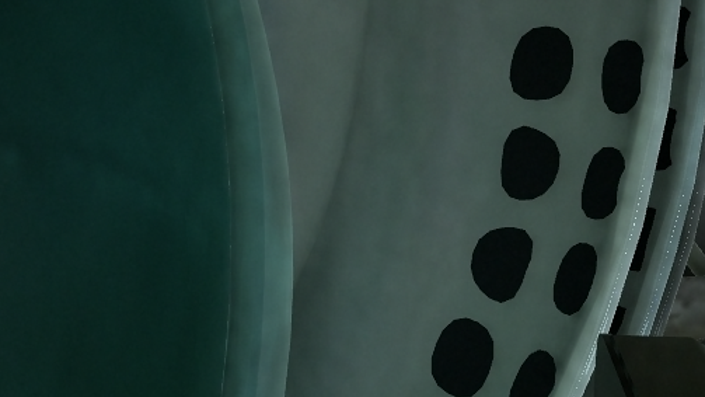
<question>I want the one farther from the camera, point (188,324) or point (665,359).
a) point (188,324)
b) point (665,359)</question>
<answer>a</answer>
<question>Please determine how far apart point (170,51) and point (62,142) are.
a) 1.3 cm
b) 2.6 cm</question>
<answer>b</answer>
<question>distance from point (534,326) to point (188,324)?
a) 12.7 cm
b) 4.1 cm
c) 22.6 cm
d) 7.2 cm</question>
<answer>b</answer>
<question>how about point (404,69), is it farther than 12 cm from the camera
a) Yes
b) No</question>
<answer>a</answer>
